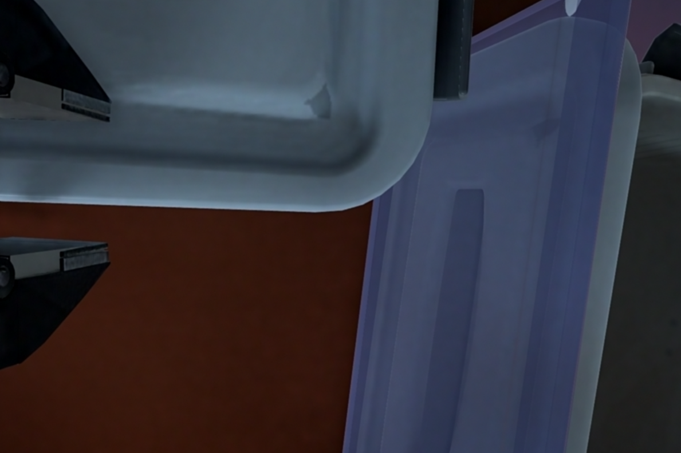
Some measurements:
**Question:** I need the distance between the fingertips and the spot at pixel (146, 131). Roughly is fine.
**Answer:** about 3 cm

**Question:** whats the distance to the spot at pixel (429, 74) from the gripper fingers
Roughly is fine.
**Answer:** about 12 cm

